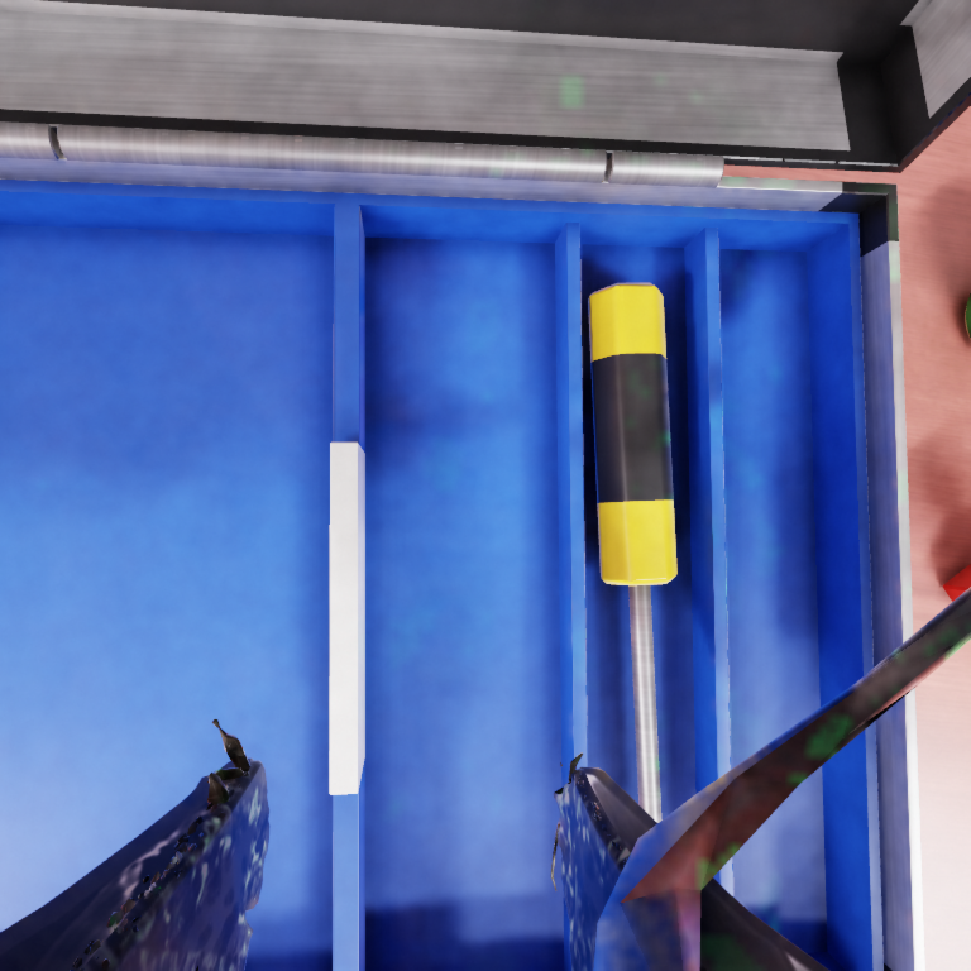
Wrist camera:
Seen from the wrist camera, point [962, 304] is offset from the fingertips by 224 millimetres to the right.
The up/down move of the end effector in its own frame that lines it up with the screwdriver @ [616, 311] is 53 millimetres up.
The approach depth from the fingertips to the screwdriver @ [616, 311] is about 75 millimetres.
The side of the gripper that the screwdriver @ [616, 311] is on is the right.
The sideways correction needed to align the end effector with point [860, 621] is 87 millimetres to the right.
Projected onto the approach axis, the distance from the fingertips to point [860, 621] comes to 53 millimetres.
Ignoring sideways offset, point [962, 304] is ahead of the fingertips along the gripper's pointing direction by 237 millimetres.
